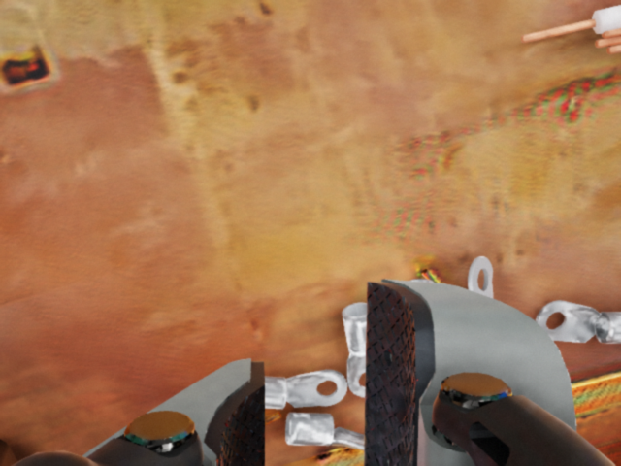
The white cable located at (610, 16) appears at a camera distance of 0.151 meters.
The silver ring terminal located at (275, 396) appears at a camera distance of 0.184 meters.
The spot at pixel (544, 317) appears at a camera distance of 0.196 meters.
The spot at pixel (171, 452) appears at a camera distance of 0.068 meters.
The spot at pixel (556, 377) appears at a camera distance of 0.078 meters.
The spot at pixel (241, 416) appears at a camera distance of 0.097 meters.
